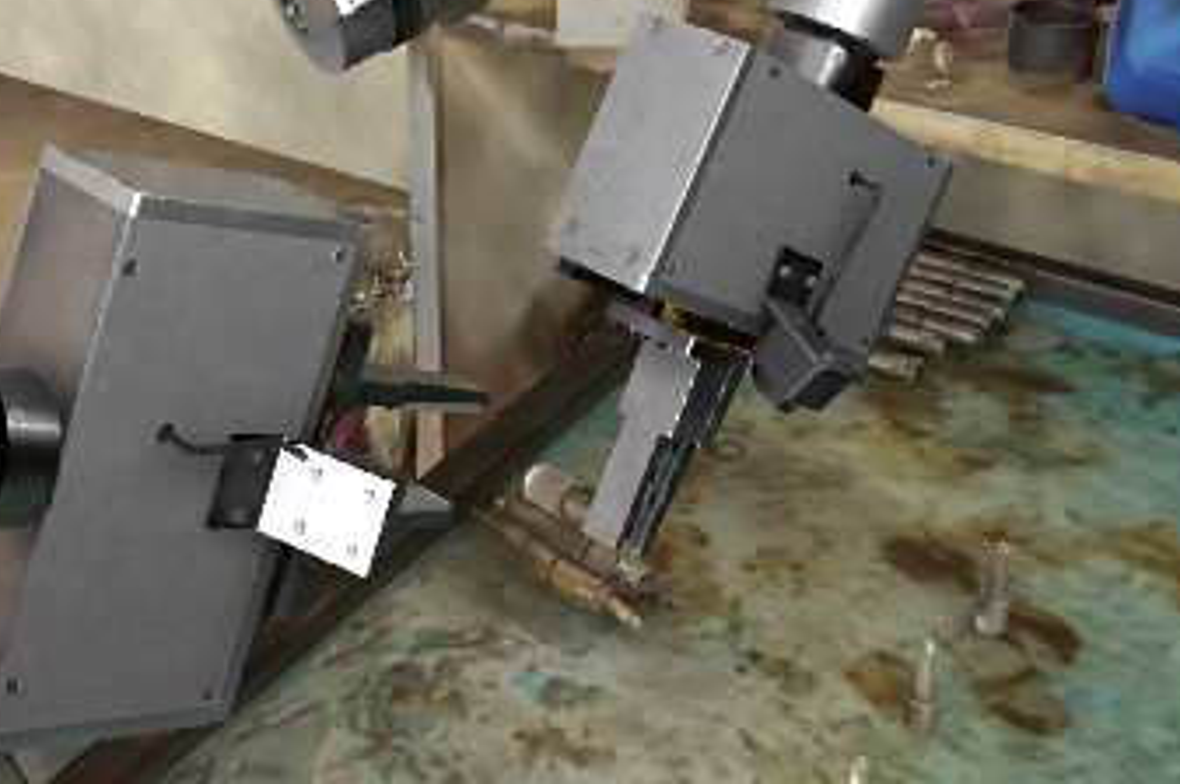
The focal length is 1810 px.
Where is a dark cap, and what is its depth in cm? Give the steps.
Position in the image: (1041, 40)
Endpoints: (1005, 34), (1095, 47)
Apparent span = sqrt((1095 - 1005)**2 + (47 - 34)**2) = 91 px
Physical span ~ 5.2 cm
Depth = focal length * physical span / apparent span = 1810 * 5.2 / 91 = 103.4 cm
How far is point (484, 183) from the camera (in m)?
1.365
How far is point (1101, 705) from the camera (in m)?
0.774
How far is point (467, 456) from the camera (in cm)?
91.9
